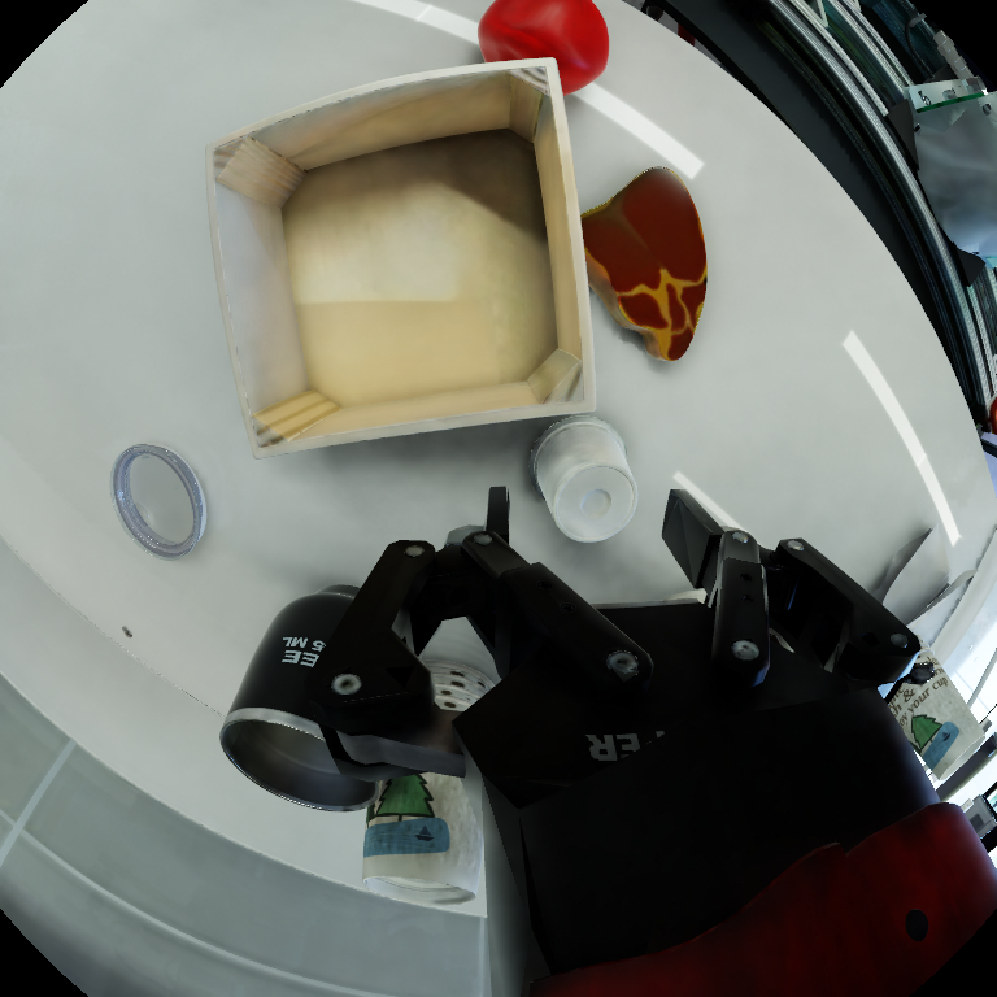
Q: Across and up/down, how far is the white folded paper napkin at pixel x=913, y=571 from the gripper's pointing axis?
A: right 290 mm and down 75 mm
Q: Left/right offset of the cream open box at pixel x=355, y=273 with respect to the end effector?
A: left 102 mm
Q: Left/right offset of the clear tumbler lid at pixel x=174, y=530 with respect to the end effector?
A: left 243 mm
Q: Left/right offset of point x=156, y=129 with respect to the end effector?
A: left 235 mm
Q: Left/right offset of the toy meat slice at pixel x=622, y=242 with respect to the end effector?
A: right 20 mm
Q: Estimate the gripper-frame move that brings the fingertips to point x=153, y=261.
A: left 231 mm, up 127 mm and forward 59 mm
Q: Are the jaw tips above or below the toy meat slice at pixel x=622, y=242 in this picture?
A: below
